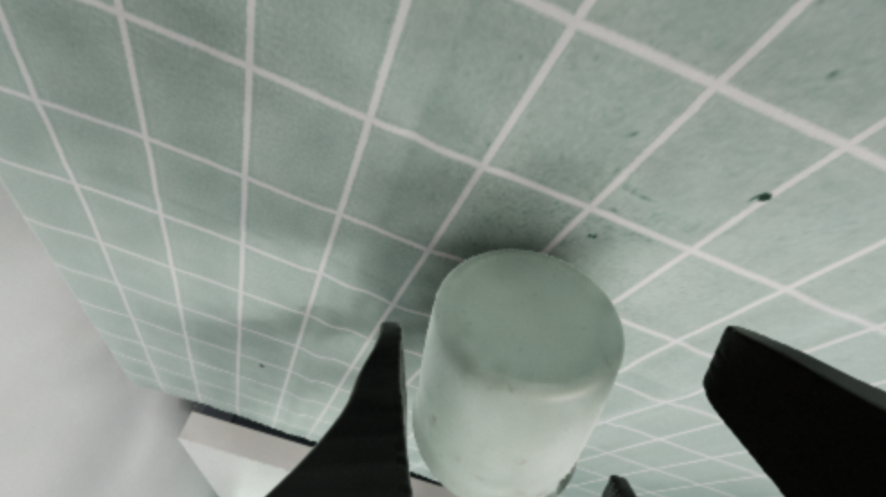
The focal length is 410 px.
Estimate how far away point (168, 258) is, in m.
0.219
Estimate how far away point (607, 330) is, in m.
0.125
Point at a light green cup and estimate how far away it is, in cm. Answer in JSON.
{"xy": [510, 436], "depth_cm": 12.4}
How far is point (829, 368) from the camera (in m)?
0.091
